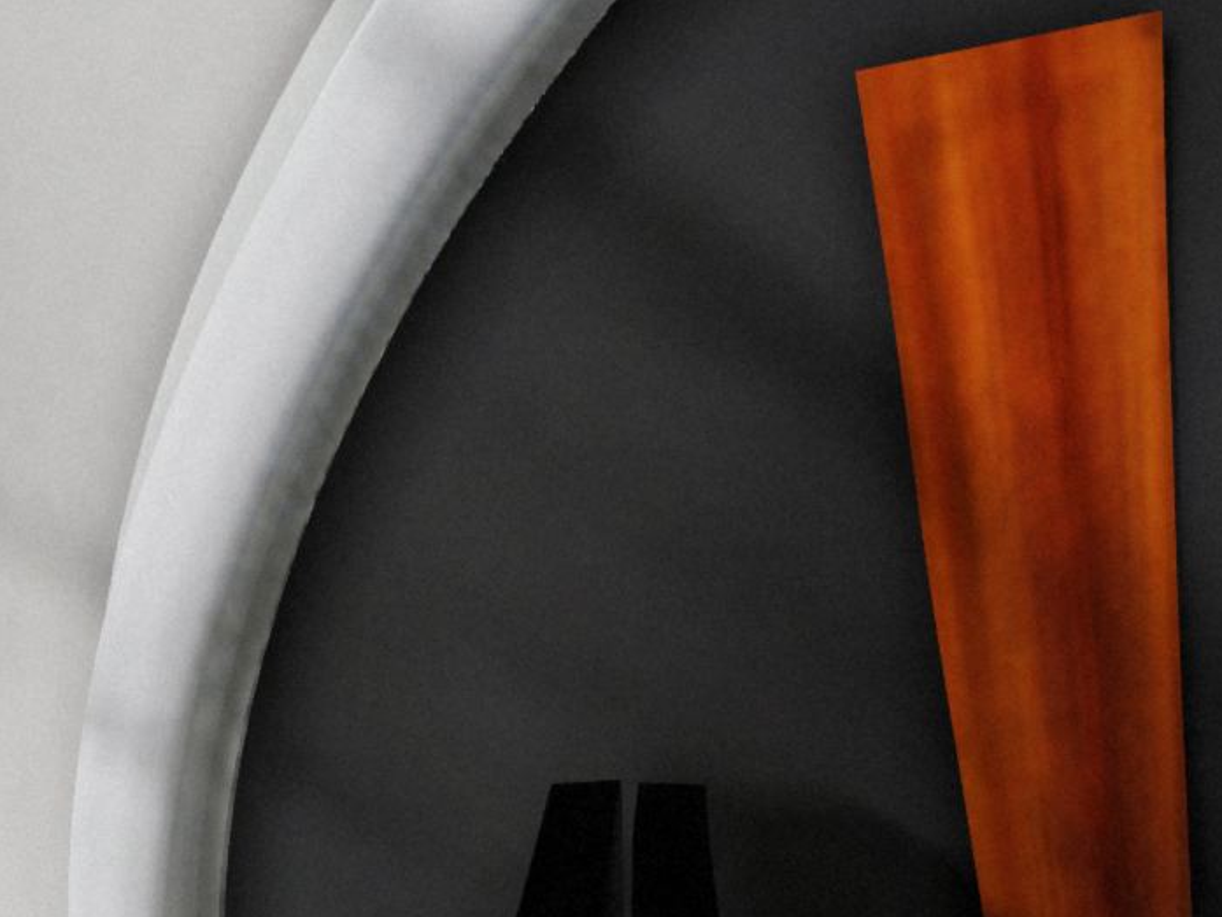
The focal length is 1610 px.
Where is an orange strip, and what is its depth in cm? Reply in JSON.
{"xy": [994, 149], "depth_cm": 14.1}
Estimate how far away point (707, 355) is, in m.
0.160
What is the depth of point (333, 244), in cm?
14.0
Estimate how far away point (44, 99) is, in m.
0.164
